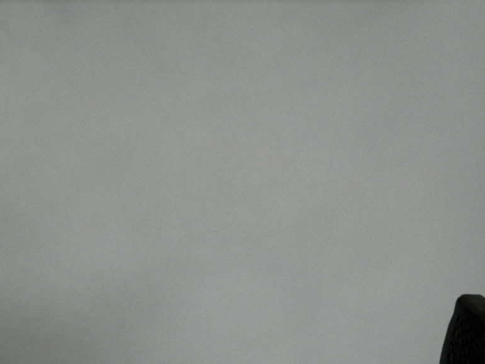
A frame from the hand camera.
Input: How far do I shift left or right to line up with the point at (x=155, y=292)?
Output: 16 mm to the left.
Input: In gripper-forward terms, how far away is the point at (x=182, y=301) from the tips?
Output: 156 mm.
Input: Are the gripper and the point at (x=182, y=301) aligned to within 50 mm? Answer yes or no.
Output: No.
